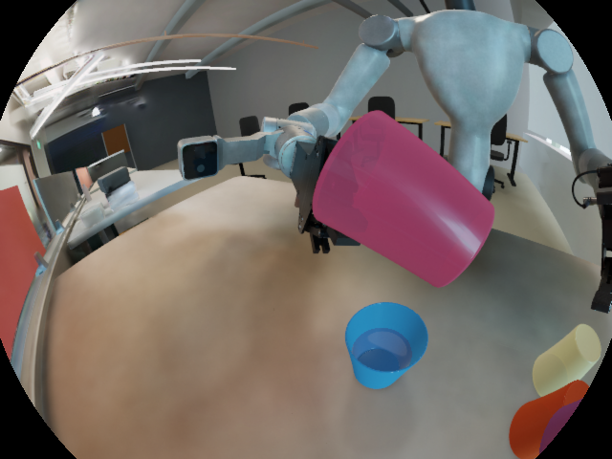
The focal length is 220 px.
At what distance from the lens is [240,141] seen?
0.771 ft

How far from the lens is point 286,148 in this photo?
0.239 metres

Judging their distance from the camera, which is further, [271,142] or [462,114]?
[462,114]

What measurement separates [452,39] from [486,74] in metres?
0.097

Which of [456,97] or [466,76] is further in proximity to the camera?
[456,97]

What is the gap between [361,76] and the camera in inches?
18.79

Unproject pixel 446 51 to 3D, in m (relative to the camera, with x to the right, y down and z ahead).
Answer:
(0.288, -0.366, 0.290)

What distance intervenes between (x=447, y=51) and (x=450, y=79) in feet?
0.213

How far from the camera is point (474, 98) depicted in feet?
1.028

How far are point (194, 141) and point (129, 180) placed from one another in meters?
1.170

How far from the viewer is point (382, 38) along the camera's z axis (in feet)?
1.258

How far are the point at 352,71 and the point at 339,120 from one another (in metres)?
0.147

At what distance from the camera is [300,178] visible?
0.211m

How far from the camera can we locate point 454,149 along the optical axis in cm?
44.2

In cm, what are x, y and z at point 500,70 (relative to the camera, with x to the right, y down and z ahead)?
(38.7, -31.6, 23.9)

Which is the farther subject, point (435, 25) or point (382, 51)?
point (382, 51)

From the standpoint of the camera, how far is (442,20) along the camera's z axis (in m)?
0.255
